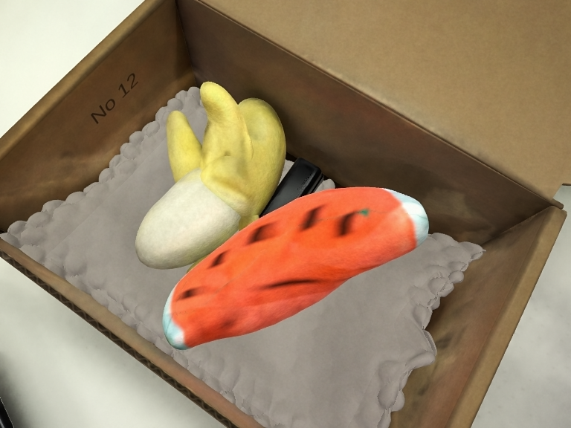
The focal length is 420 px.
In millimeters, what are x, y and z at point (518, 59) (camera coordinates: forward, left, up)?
(208, -115, 76)

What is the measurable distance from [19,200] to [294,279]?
0.486ft

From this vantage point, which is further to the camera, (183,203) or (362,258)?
(183,203)

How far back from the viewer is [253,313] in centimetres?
20.1

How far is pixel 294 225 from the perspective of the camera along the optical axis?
0.20 meters

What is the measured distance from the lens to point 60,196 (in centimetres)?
24.5

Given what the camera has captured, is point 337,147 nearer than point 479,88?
No

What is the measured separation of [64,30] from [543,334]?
0.43 m

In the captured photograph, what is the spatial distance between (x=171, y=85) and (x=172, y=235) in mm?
112

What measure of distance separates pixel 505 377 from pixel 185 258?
0.709 ft

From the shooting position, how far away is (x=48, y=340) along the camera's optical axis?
280 mm

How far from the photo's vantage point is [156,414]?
0.27 metres

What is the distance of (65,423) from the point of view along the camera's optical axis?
26.5cm

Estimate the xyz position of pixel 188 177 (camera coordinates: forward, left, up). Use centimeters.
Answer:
(23.9, 5.5, 2.0)

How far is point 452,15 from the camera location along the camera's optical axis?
0.21m

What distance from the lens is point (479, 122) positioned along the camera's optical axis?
20.1 centimetres

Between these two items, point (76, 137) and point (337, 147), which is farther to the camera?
point (337, 147)

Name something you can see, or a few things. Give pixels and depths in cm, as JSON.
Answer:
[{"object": "toy watermelon slice", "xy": [213, 296], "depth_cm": 19.4}, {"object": "plush banana", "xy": [242, 177], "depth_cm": 23.2}]
